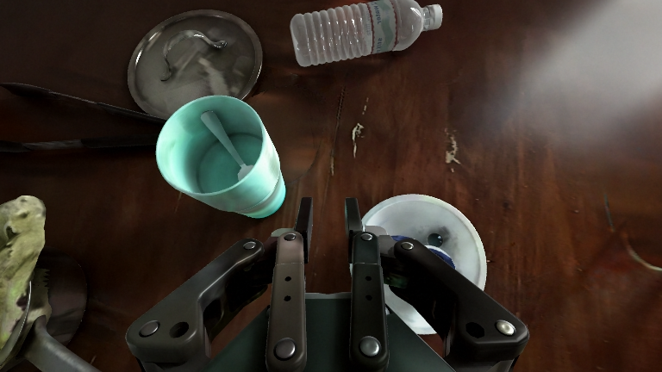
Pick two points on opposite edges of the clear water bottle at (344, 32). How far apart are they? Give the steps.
Real size ≈ 18.1 cm
Endpoints: (293, 41), (430, 18)
Size in the image = sqrt((430 - 293)^2 + (41 - 18)^2) = 139 px
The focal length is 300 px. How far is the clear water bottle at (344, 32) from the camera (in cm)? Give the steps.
Distance = focal length * real size / size in the image = 300 * 18.1 / 139 = 39.1 cm
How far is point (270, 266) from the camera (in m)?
0.134
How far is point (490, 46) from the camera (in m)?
0.414
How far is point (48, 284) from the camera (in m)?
0.288
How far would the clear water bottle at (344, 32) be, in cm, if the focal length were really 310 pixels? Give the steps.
Distance = focal length * real size / size in the image = 310 * 18.1 / 139 = 40.4 cm
